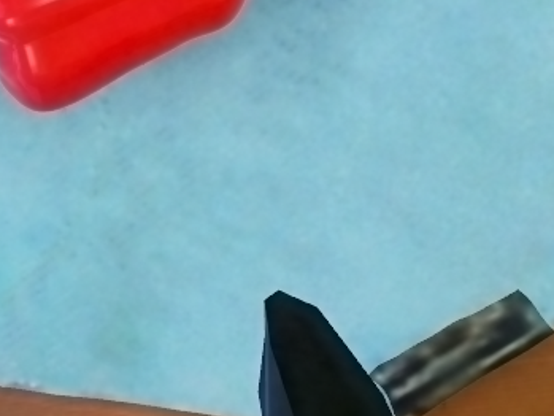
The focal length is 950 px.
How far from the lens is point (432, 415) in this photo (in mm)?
289

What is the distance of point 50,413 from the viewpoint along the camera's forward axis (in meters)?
0.270

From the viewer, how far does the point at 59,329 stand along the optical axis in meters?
0.256

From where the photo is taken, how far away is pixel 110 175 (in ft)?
0.785

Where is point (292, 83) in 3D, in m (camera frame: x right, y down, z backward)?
(0.003, -0.031, -0.236)

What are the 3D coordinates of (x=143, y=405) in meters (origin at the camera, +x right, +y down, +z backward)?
(-0.039, 0.056, -0.274)

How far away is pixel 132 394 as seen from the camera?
267 mm

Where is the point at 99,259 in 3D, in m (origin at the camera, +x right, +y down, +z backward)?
(-0.047, 0.014, -0.249)

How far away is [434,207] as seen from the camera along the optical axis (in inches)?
10.13

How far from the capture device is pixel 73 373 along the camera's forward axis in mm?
262

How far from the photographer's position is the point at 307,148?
0.245 m

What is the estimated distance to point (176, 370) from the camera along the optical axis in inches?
10.51
